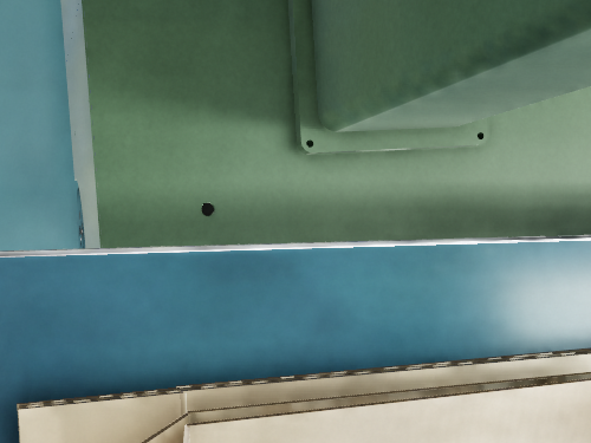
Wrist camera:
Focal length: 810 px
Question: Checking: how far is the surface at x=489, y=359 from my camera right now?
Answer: 29.2 centimetres

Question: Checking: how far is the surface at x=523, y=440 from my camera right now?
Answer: 27.1 centimetres

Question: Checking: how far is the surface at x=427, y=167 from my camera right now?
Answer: 77.4 centimetres

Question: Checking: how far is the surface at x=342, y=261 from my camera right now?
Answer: 28.2 centimetres

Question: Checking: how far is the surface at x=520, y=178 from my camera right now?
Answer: 80.5 centimetres

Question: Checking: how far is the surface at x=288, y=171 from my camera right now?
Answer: 73.1 centimetres

